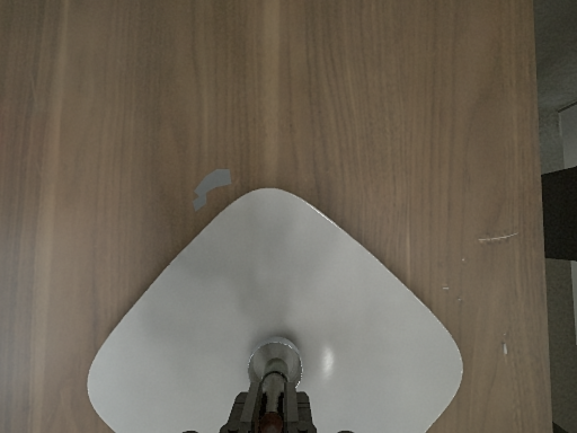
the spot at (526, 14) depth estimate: 23.5 cm
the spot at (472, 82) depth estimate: 23.1 cm
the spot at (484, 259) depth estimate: 22.2 cm
